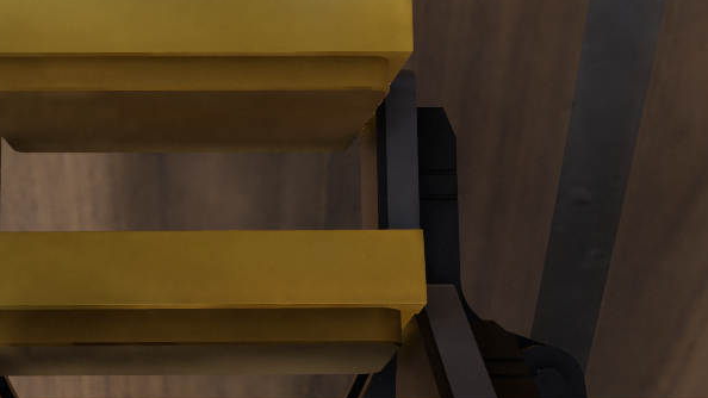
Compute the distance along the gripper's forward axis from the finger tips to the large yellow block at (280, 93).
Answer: 9 mm
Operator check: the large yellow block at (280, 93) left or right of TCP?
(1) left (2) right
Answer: 2
